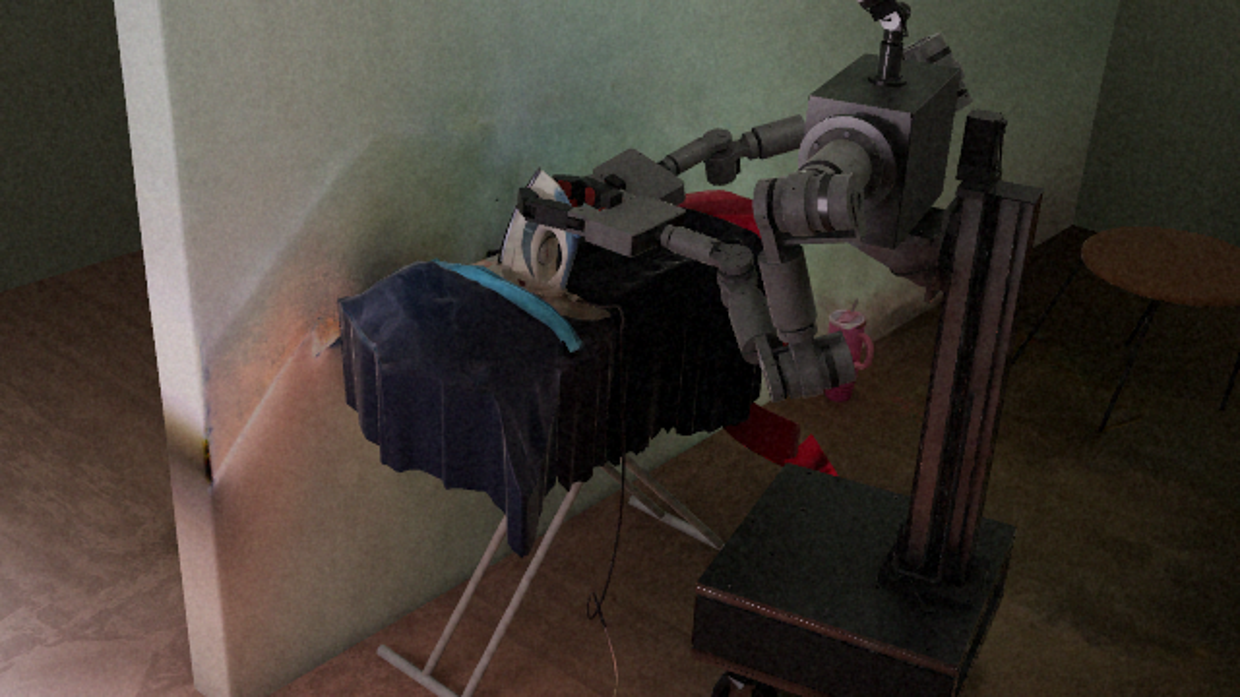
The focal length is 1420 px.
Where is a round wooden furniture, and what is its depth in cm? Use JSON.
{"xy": [1116, 270], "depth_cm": 407.0}
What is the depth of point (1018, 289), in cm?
246.8
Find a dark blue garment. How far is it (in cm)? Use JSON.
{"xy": [433, 392], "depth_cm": 254.5}
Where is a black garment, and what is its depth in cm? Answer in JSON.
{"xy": [597, 339], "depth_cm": 268.3}
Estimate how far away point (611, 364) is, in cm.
275.6
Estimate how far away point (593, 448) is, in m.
2.769
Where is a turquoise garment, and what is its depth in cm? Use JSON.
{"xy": [506, 291], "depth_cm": 266.6}
